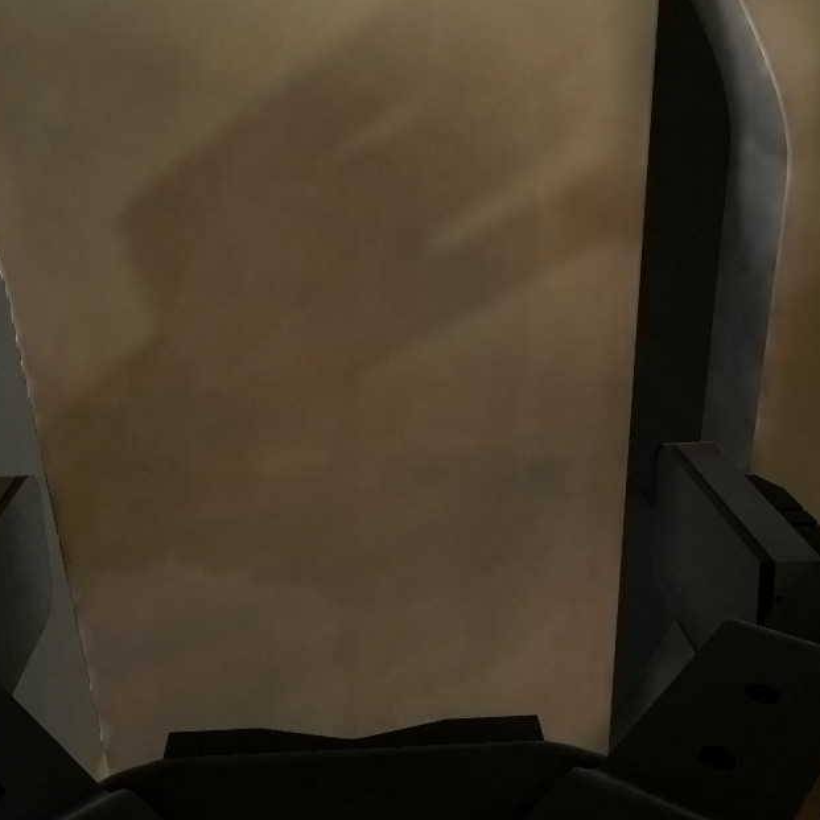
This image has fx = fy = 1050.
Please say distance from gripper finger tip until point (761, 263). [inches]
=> Close to 2.7 in.
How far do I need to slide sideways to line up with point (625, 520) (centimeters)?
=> Probably 10.3 cm right.
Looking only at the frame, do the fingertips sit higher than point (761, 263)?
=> No.
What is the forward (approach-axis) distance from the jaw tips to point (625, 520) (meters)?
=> It's 0.207 m.
